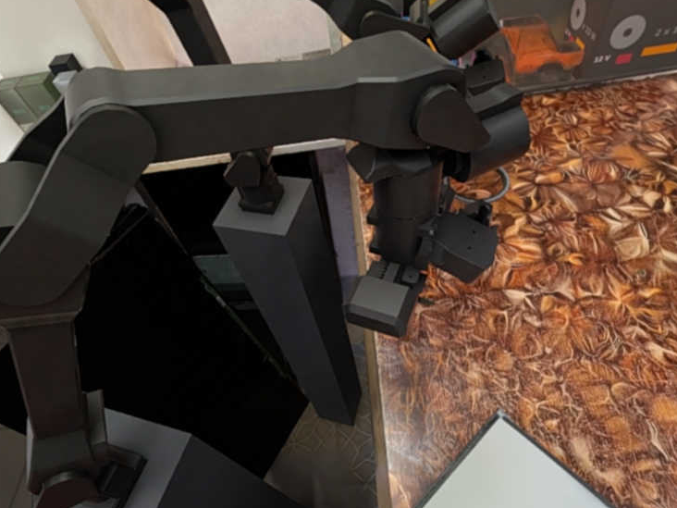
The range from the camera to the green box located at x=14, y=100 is 1019 millimetres.
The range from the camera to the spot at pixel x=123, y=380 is 1001 millimetres.
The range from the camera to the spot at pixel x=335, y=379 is 1179 millimetres.
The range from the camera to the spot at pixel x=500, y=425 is 402 millimetres.
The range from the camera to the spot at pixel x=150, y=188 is 1224 millimetres.
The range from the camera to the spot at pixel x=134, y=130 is 201 millimetres.
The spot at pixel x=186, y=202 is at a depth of 1271 millimetres.
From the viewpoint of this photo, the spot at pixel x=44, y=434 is 332 millimetres away.
